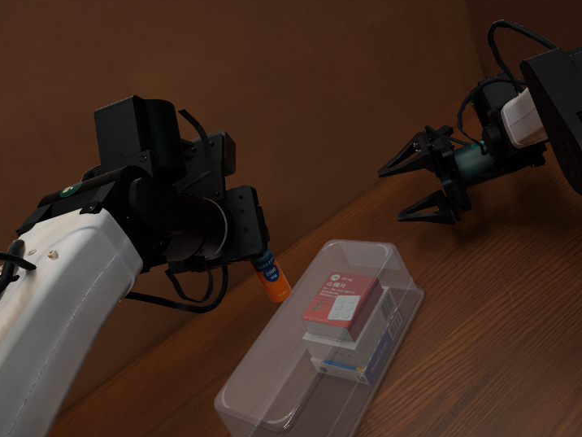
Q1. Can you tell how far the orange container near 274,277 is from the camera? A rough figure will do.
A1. It's roughly 62 cm from the lens.

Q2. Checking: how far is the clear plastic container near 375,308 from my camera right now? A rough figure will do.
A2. That's 67 cm.

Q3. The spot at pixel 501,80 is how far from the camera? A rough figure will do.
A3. It's 61 cm away.

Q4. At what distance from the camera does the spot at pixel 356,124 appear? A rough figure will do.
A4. The camera is 99 cm from the spot at pixel 356,124.

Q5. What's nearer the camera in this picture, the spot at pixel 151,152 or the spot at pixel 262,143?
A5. The spot at pixel 151,152 is nearer the lens.

